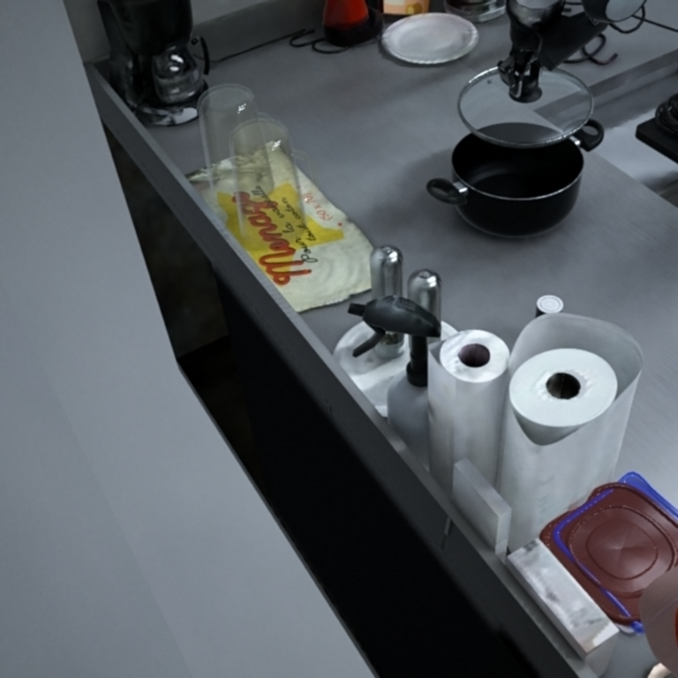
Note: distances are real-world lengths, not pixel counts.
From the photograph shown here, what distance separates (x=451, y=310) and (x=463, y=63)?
32.77 inches

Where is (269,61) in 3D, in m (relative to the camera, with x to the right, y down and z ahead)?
(-0.171, -0.683, 2.154)

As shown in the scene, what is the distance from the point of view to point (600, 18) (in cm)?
132.4

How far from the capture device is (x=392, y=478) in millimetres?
1268

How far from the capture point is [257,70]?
2.129 meters

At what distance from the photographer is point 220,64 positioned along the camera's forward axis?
2.163 meters

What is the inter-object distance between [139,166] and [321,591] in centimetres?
112.0

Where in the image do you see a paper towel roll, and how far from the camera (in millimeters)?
[551, 420], 993 millimeters

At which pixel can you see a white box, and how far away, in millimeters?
(587, 621), 994 millimeters

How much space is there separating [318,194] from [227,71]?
0.570 m

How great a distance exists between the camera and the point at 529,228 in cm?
159.4

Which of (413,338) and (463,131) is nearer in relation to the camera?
(413,338)

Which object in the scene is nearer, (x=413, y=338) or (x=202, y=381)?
(x=413, y=338)

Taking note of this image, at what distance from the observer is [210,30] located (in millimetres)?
2107

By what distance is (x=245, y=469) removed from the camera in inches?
96.11

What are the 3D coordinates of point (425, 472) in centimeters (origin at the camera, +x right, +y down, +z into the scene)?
(11.5, 17.9, 117.1)

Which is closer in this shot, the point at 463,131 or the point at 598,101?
the point at 463,131

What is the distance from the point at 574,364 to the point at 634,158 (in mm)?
1217

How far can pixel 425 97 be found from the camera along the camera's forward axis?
1989 millimetres
